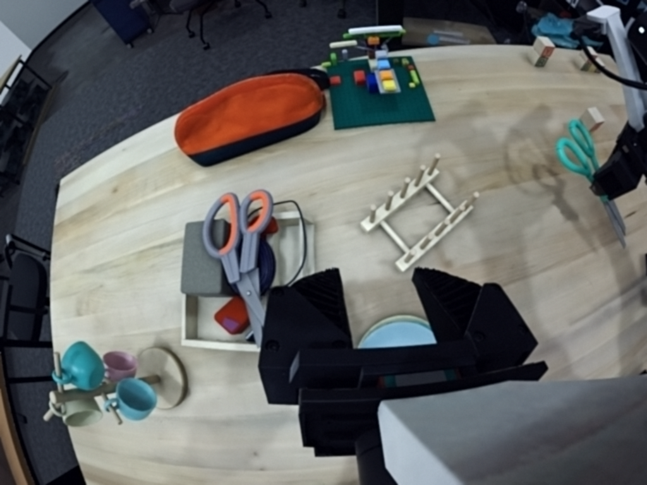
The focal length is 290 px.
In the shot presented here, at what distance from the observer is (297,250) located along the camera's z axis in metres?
0.380

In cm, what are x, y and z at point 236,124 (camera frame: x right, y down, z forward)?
(-12.4, -16.9, 38.0)

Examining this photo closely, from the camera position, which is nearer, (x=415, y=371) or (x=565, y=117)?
(x=415, y=371)

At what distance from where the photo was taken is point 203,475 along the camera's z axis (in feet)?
1.046

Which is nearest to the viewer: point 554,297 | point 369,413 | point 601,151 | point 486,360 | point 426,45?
point 369,413

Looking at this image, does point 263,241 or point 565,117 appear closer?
point 263,241

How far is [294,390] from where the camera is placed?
0.108 meters

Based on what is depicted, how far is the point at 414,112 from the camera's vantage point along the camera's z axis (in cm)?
41.1

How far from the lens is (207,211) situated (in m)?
0.422

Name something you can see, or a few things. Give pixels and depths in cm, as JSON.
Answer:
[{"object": "teal scissors", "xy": [562, 155], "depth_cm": 27.0}, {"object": "wooden dish rack", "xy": [402, 197], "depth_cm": 36.1}, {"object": "teal cup", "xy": [92, 372], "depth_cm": 21.5}, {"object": "grey scissors", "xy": [243, 278], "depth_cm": 30.9}, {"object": "green toy brick baseplate", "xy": [392, 87], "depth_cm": 35.3}]

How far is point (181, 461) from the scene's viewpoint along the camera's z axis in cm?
32.8

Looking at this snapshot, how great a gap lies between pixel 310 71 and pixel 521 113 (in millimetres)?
370

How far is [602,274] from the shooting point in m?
0.307

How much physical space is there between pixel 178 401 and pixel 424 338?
0.350m

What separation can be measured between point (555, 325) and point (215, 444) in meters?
0.513

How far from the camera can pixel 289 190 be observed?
1.344ft

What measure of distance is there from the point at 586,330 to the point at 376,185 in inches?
15.48

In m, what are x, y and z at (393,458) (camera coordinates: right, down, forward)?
(0.018, 0.054, 0.057)
